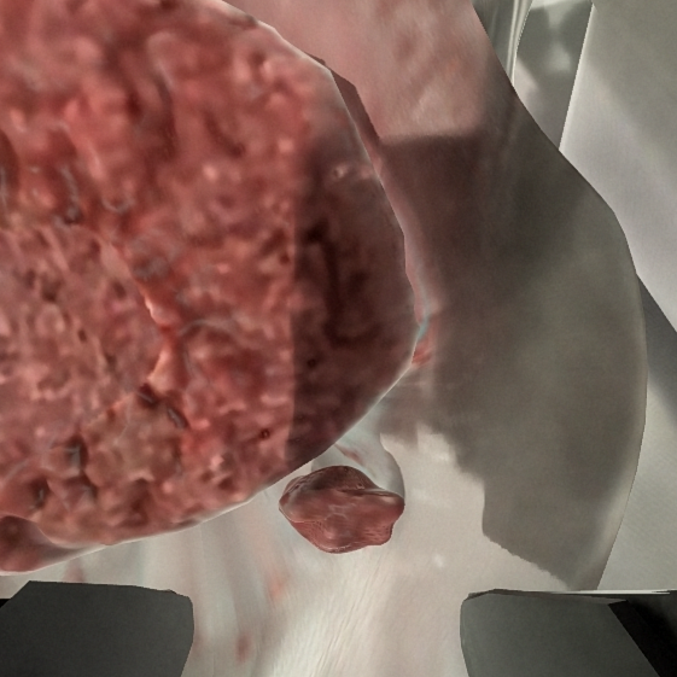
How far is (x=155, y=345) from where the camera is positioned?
113 millimetres

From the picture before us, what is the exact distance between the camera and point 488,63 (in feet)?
0.363

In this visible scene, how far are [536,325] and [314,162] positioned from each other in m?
0.087

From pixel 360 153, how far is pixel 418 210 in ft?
0.104

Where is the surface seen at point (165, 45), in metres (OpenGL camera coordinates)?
(-0.042, 0.072, -0.099)

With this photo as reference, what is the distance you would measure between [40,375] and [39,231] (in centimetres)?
4.0

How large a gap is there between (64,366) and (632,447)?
0.158 meters

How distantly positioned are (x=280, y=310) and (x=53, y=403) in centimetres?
7.0

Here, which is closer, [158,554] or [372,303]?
[372,303]

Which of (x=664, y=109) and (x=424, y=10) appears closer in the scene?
(x=424, y=10)

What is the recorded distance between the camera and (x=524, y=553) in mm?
108

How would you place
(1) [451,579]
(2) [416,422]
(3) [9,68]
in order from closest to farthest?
(3) [9,68] < (1) [451,579] < (2) [416,422]

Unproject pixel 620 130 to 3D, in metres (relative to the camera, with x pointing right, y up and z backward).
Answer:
(0.131, 0.096, -0.184)

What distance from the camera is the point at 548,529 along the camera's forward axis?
107mm

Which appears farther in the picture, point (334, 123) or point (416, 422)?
point (416, 422)

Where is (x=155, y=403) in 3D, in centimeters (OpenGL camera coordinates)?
(-5.3, -1.9, -11.6)

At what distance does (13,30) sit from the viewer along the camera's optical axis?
9.3 cm

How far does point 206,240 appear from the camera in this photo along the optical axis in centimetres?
10.9

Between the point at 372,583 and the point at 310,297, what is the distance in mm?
99

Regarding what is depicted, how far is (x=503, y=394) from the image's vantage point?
0.130 metres

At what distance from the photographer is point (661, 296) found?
20.1cm

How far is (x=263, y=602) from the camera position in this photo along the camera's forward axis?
15.7 centimetres

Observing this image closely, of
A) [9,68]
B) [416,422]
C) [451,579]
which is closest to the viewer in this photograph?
[9,68]
